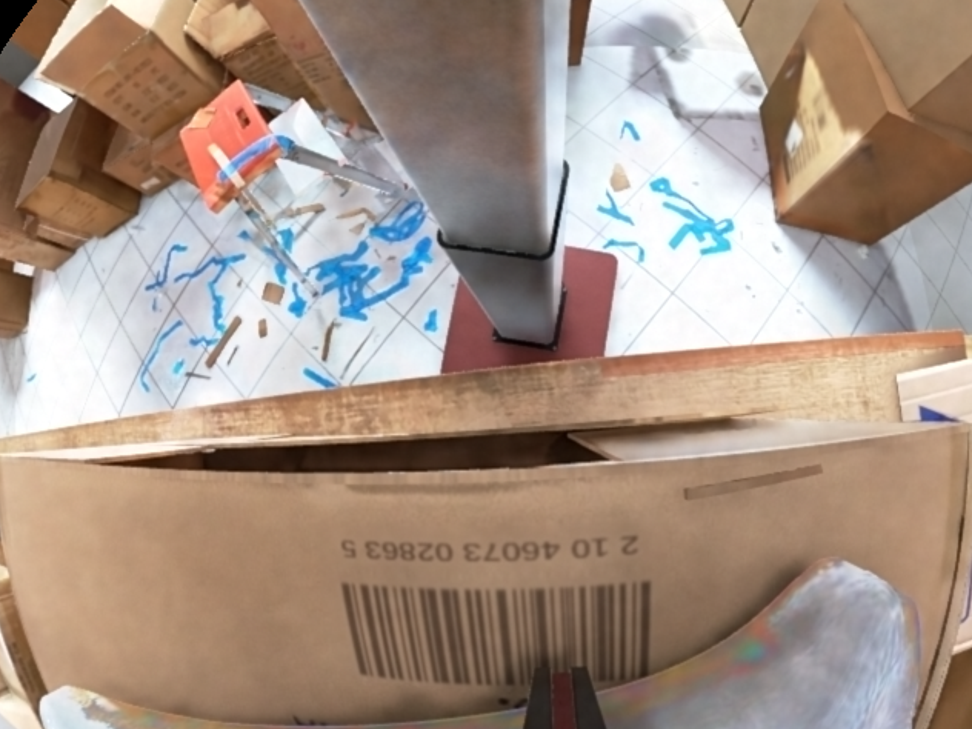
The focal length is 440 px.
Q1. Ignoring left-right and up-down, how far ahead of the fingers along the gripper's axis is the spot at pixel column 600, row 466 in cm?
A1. 2.3

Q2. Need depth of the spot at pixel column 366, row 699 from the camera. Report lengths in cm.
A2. 12.2

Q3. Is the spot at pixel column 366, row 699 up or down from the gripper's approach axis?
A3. down

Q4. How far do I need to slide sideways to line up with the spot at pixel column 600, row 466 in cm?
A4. right: 1.1

